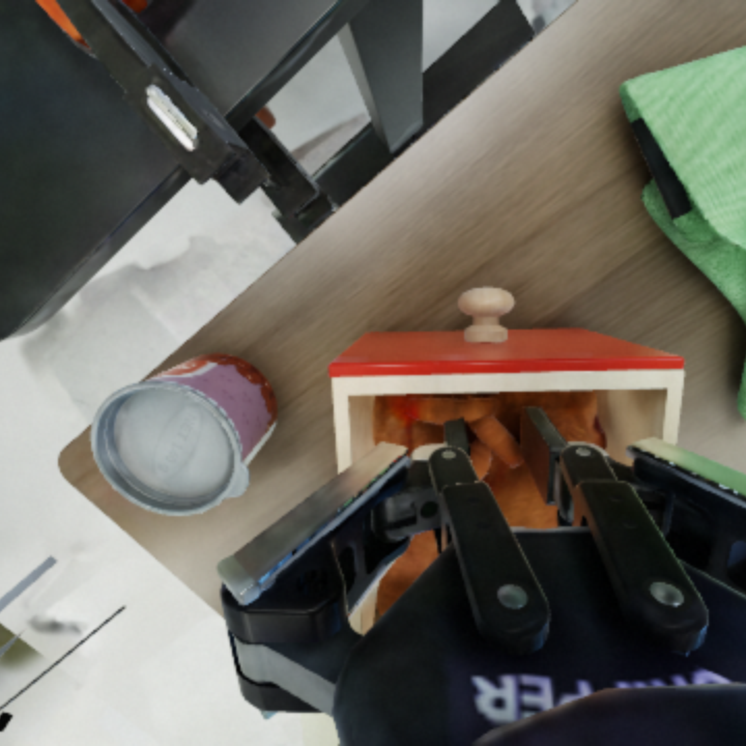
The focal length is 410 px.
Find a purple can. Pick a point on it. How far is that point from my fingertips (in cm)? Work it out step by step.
Where the fingertips would meet: pixel (491, 430), depth ≈ 17.0 cm
Purple can: pixel (245, 403), depth ≈ 19.8 cm
Forward = object depth − fingertip depth = 19.8 − 17.0 = 2.8 cm
Right of the fingertips ≈ -11.2 cm
Down from the fingertips ≈ -0.9 cm
Total distance = √(forward² + right² + down²) = √(2.8² + (-11.2)² + (-0.9)²) = 11.6 cm
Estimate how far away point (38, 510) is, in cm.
111.5
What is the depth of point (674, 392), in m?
0.13
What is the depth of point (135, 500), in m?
0.19
